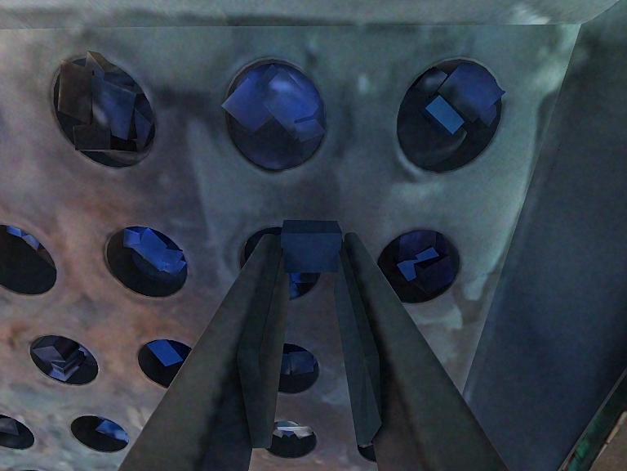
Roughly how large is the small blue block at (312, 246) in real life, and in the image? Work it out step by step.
Physical size ≈ 1.6 cm
Opposite edges: (280, 246), (341, 246)
Size in the image = 341 - 280 = 61 px
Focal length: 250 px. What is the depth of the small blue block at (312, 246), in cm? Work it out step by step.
Depth = focal length * physical size / size in the image = 250 * 1.6 / 61 = 6.6 cm
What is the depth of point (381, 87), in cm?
7.9
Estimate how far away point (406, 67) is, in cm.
7.7
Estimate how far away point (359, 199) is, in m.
0.09
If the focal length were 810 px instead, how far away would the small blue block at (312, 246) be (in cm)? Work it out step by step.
Depth = focal length * physical size / size in the image = 810 * 1.6 / 61 = 21.2 cm
